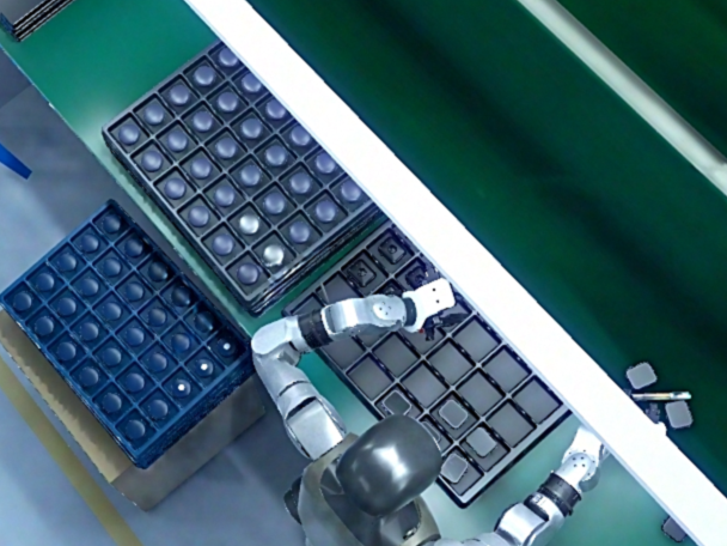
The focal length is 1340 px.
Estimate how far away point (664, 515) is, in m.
2.22
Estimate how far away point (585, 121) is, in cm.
247.3
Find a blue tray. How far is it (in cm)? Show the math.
Position in the image: (184, 369)
Edges: (54, 246), (204, 417)
Apparent span = √((204 - 54)² + (417 - 246)²) = 227 px
Physical span ≈ 46.1 cm
Depth = focal length × physical span / apparent span = 1340 × 46.1 / 227 = 272.1 cm
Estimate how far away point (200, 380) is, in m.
2.60
